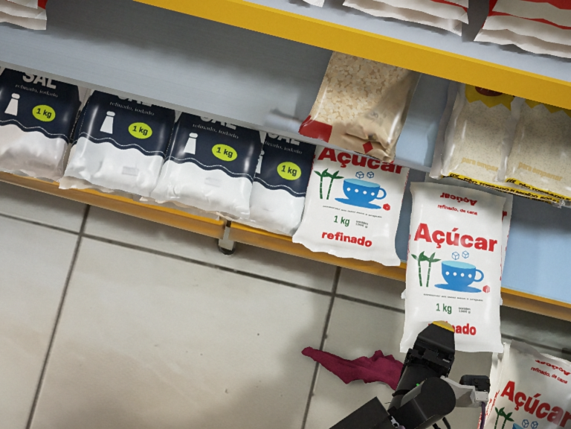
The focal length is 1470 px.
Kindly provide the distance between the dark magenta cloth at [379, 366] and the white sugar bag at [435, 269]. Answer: 28 centimetres
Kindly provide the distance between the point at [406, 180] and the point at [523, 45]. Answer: 58 centimetres
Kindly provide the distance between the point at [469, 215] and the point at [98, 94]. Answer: 59 centimetres
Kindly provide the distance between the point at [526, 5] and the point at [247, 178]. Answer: 69 centimetres
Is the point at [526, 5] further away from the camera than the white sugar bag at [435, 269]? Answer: nope
